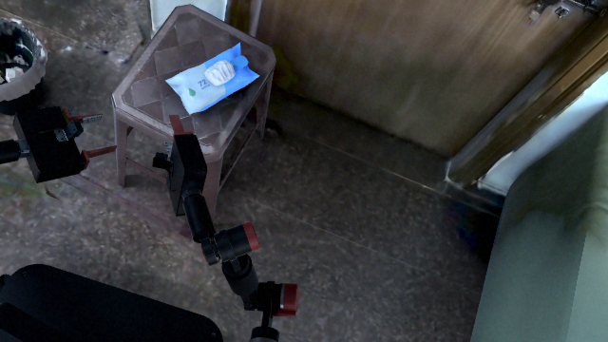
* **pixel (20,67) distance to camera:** 2.04 m
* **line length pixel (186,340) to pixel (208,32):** 0.78 m
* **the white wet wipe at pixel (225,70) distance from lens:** 1.54 m
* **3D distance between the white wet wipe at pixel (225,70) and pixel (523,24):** 0.75 m
